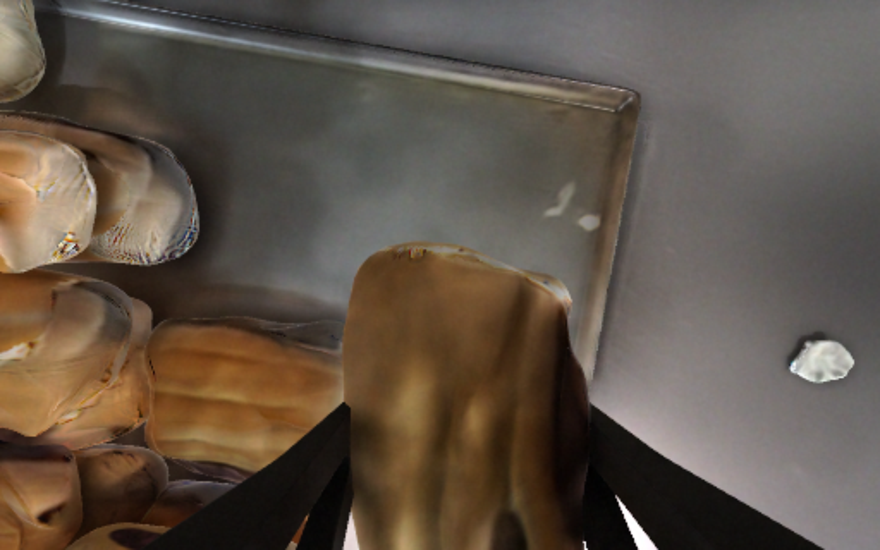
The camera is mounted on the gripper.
How far away is the white scrap at x=837, y=363 from the hand's fingertips? I need it in centimeters. -> 23.7cm
How far away is the filled bun at x=91, y=421 from the hand's fingertips? I need it in centimeters. -> 18.6cm
